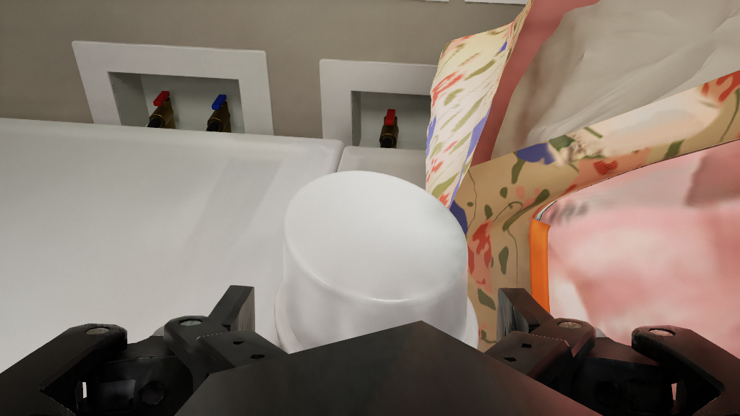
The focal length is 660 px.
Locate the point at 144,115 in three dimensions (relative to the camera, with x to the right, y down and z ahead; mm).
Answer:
(-361, -148, 1060)

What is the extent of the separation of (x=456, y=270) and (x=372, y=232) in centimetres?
2.4

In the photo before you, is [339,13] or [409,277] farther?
[339,13]

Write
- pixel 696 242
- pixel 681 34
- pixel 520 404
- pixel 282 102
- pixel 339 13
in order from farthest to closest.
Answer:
pixel 282 102, pixel 339 13, pixel 681 34, pixel 696 242, pixel 520 404

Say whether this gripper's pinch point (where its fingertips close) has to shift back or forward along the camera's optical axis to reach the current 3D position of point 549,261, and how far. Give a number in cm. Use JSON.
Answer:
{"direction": "forward", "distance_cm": 5.0}

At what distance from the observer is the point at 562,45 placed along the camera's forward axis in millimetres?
433

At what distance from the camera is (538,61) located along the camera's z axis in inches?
18.07

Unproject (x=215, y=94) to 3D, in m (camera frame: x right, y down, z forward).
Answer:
(-0.242, -0.178, 1.036)

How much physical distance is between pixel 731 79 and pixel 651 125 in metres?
0.031

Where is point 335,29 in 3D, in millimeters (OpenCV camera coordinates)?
(-45, -231, 858)

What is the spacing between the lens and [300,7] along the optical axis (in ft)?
2.775

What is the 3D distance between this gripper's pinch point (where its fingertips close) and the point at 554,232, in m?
0.087

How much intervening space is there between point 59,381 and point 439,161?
1.124ft

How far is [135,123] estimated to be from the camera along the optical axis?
103.0 cm

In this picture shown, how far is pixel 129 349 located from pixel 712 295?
0.644 feet

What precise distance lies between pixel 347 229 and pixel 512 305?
0.049 m

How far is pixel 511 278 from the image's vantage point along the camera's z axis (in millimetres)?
280

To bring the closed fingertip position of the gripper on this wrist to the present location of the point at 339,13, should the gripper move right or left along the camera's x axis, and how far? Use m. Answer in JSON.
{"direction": "left", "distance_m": 0.041}

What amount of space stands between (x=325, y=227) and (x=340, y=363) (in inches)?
3.98

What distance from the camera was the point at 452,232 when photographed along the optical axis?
164 millimetres

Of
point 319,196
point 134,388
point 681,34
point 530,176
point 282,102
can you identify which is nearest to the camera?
point 134,388

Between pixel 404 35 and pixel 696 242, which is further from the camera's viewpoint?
pixel 404 35

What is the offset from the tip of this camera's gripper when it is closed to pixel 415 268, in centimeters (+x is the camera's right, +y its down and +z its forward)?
(0.8, -1.8, -4.9)

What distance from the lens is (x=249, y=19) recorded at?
2.835ft

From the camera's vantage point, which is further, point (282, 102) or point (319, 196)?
point (282, 102)

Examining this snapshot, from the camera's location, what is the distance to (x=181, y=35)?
890mm

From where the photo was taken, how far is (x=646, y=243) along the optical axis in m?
0.242
